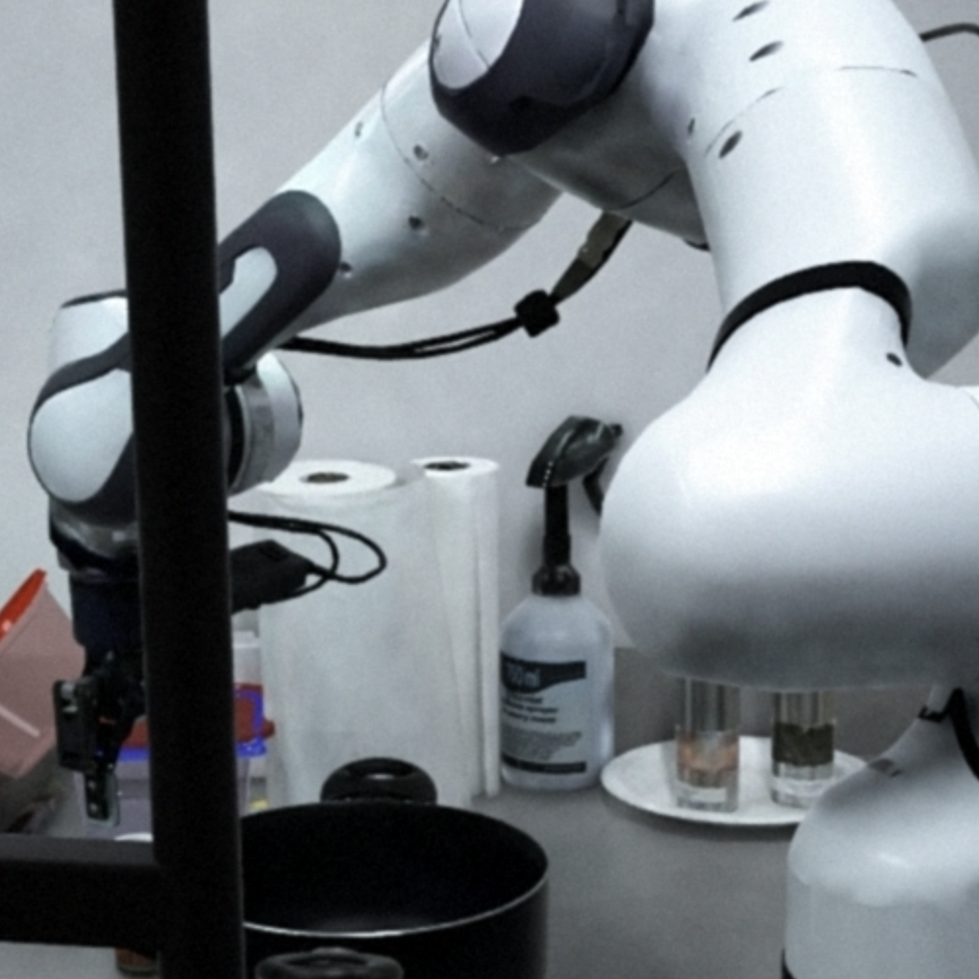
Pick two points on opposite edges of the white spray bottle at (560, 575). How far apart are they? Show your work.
True size ≈ 31.3 cm
Edges: (554, 792), (565, 420)
Apparent size = sqrt((565 - 554)^2 + (792 - 420)^2) = 372 px
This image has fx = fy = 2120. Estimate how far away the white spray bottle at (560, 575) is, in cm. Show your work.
Depth = focal length * true size / apparent size = 2120 * 31.3 / 372 = 178.4 cm
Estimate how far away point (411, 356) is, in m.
1.165
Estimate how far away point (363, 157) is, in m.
1.124
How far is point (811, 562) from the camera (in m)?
0.720
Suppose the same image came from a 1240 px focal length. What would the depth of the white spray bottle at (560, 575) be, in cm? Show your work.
Depth = focal length * true size / apparent size = 1240 * 31.3 / 372 = 104.3 cm
